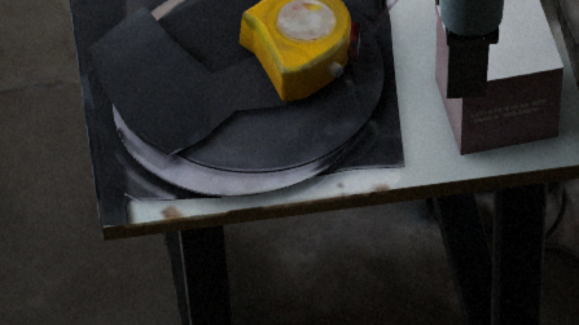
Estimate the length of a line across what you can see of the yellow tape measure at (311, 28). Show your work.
Physical span ≈ 8.6 cm
Opposite edges: (263, 65), (344, 4)
Span in pixels = √((344 − 263)² + (65 − 4)²) = 101 px
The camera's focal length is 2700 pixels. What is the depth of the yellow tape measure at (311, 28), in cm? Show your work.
Distance = focal length × physical span ÷ span in pixels = 2700 × 8.6 ÷ 101 = 229.9 cm
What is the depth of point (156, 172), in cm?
223.8
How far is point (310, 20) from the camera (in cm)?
227.5
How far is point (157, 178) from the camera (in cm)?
224.8
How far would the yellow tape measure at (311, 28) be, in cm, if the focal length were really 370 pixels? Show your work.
Distance = focal length × physical span ÷ span in pixels = 370 × 8.6 ÷ 101 = 31.5 cm
